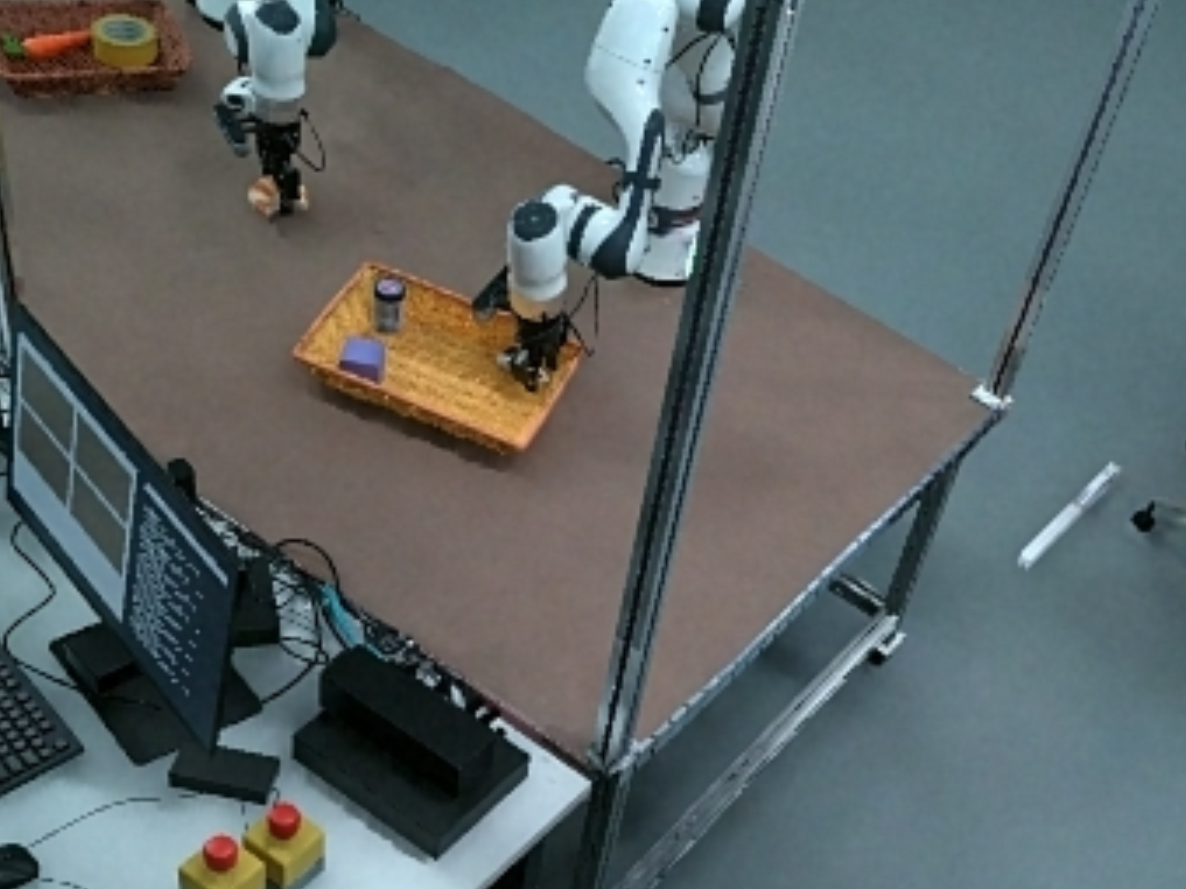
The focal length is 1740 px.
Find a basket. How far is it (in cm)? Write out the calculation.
Position in the image: (425, 407)
Edge pixels: (322, 313), (556, 405)
Apparent size = √((556 − 322)² + (405 − 313)²) = 251 px
True size ≈ 39.9 cm
Depth = focal length × true size ÷ apparent size = 1740 × 39.9 ÷ 251 = 276.6 cm
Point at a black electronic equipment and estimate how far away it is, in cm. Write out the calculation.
Position in the image: (400, 764)
Edge pixels: (318, 678), (496, 807)
Apparent size = √((496 − 318)² + (807 − 678)²) = 220 px
True size ≈ 28.4 cm
Depth = focal length × true size ÷ apparent size = 1740 × 28.4 ÷ 220 = 224.6 cm
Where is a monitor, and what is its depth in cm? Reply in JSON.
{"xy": [85, 502], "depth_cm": 216.8}
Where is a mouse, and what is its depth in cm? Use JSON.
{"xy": [1, 862], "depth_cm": 205.7}
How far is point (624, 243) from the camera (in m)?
2.611
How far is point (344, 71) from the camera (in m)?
3.403
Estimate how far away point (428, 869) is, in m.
2.216
